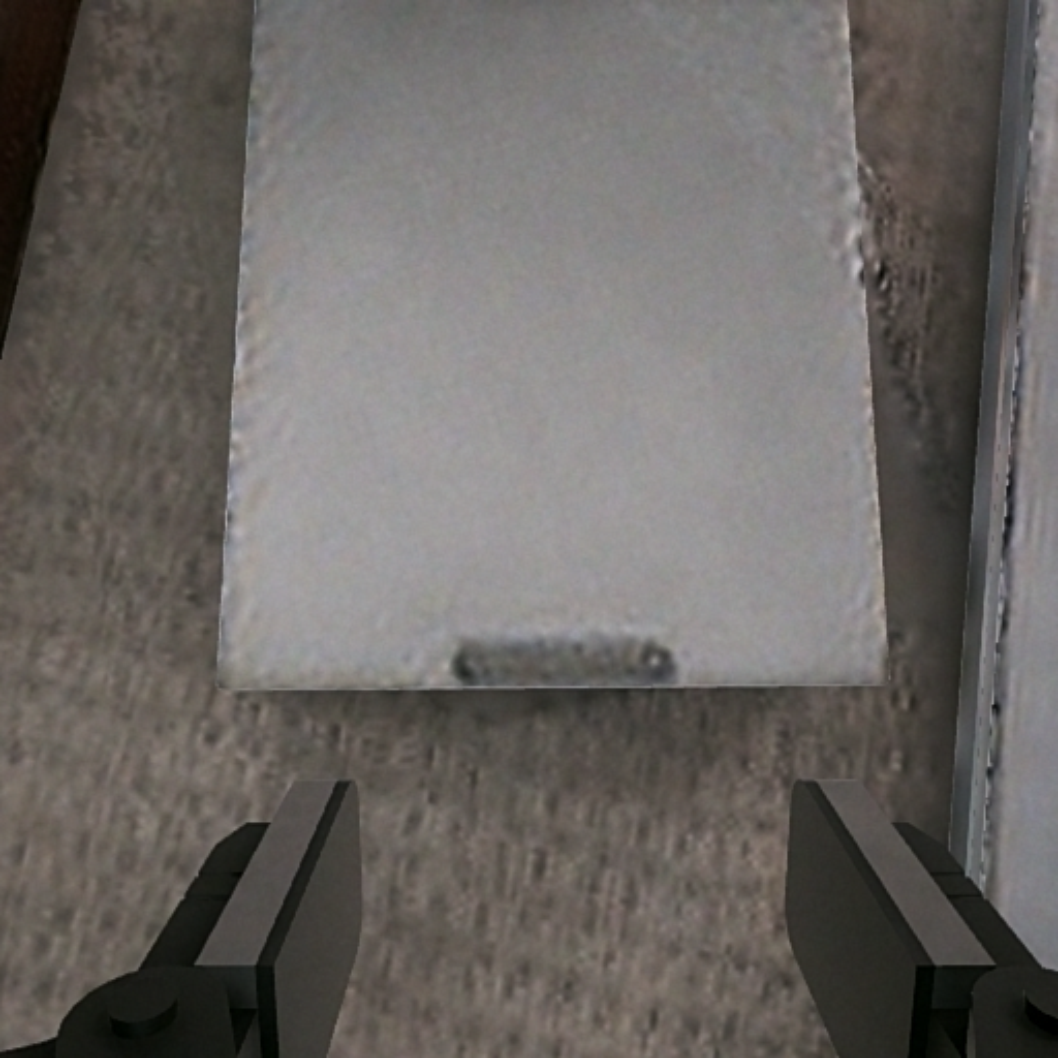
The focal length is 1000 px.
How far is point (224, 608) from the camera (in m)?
0.13
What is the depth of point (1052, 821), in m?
0.17
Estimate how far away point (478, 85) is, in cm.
14.8
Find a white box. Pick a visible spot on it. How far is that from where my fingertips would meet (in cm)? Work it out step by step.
Where the fingertips would meet: at (575, 866), depth ≈ 11.7 cm
White box: at (589, 269), depth ≈ 14.6 cm
Forward = object depth - fingertip depth = 14.6 - 11.7 = 2.9 cm
Right of the fingertips ≈ 0.3 cm
Down from the fingertips ≈ -7.8 cm
Distance = √(forward² + right² + down²) = √(2.9² + 0.3² + (-7.8)²) = 8.3 cm
